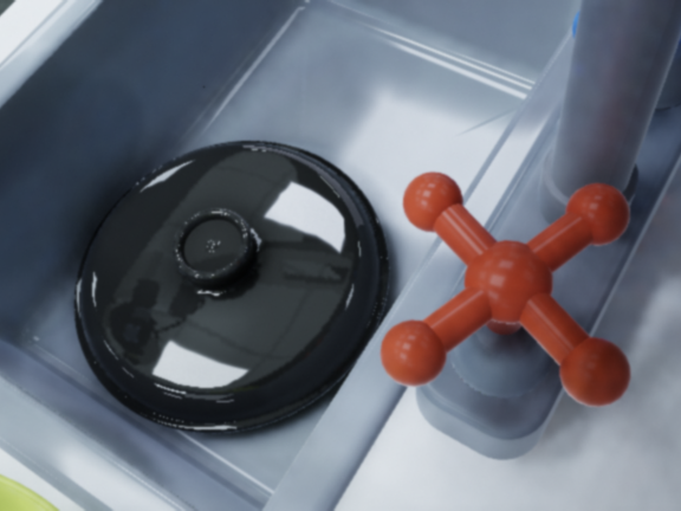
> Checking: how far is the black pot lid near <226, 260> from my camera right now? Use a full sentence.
From where the picture was taken, the black pot lid near <226, 260> is about 0.28 meters away.
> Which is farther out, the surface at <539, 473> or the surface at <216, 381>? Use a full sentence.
Between the surface at <539, 473> and the surface at <216, 381>, the one lying at greater depth is the surface at <216, 381>.
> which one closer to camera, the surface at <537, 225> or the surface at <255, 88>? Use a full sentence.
Of the surface at <537, 225> and the surface at <255, 88>, nearest the camera position is the surface at <537, 225>.
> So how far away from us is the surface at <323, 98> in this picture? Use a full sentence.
Along the camera's viewing axis, the surface at <323, 98> is 0.34 meters out.
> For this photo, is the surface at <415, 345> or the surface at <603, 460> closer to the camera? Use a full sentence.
Comparing how far the surface at <415, 345> and the surface at <603, 460> are from the camera, the nearer is the surface at <415, 345>.
